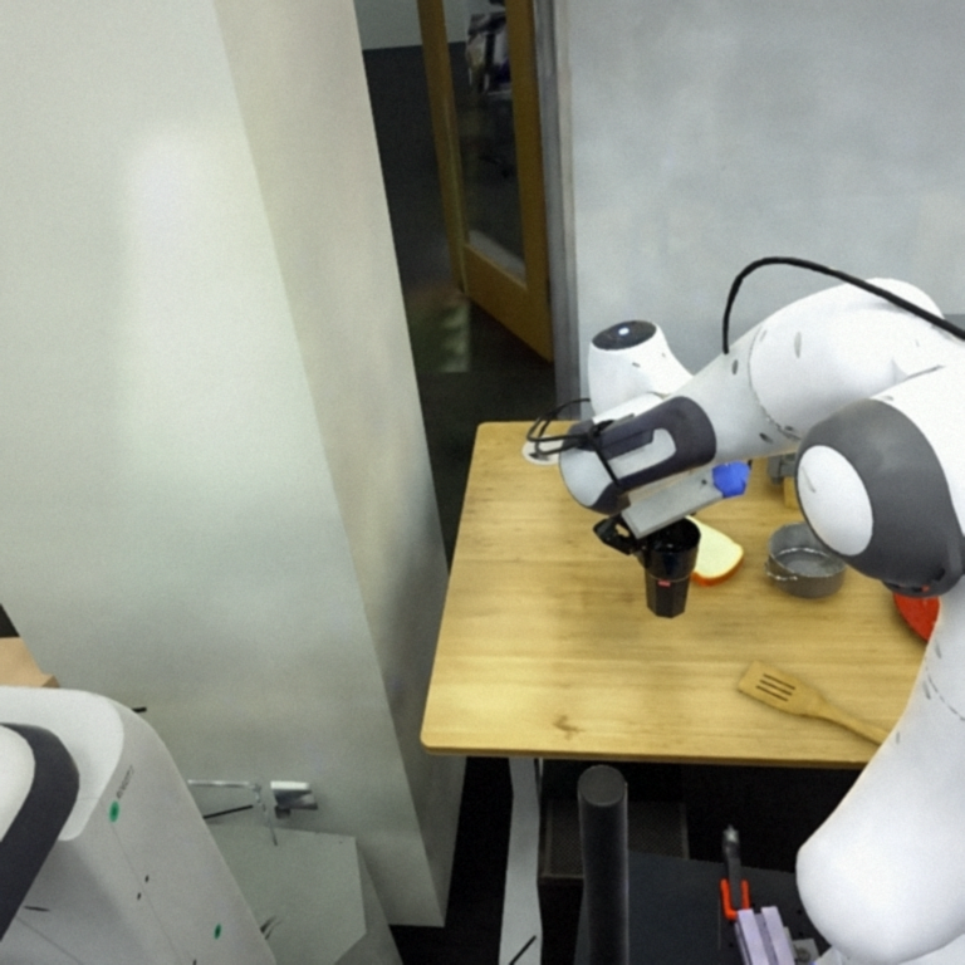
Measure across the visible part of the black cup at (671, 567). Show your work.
Real span ~ 6.1 cm
Opposite edges: (649, 563), (693, 571)
Span in the image = sqrt((693 - 649)**2 + (571 - 563)**2) = 45 px
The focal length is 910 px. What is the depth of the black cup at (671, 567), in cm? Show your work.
Depth = focal length * real span / span in the image = 910 * 6.1 / 45 = 123.4 cm
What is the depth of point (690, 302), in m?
1.81
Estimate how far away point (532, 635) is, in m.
1.35
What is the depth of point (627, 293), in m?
1.82
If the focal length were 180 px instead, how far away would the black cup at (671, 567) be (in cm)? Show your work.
Depth = focal length * real span / span in the image = 180 * 6.1 / 45 = 24.4 cm
